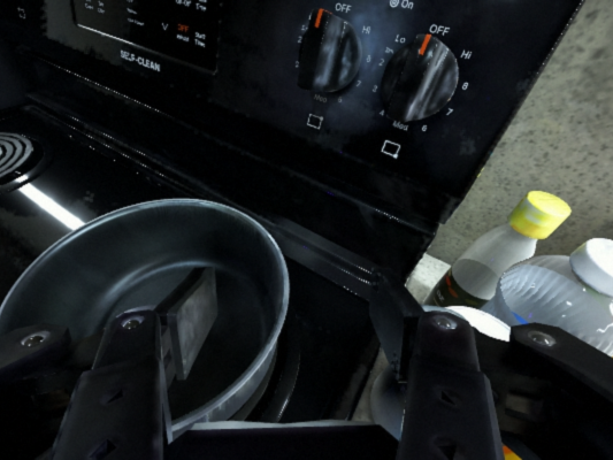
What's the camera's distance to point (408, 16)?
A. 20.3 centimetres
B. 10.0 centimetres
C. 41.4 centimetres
A
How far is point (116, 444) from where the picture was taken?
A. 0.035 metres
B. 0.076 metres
A
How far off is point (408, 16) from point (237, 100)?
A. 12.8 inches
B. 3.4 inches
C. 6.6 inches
C
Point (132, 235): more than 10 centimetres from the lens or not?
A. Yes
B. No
A
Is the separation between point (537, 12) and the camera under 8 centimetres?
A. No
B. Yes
A
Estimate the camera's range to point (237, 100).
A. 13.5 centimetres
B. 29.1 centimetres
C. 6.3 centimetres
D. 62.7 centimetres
B
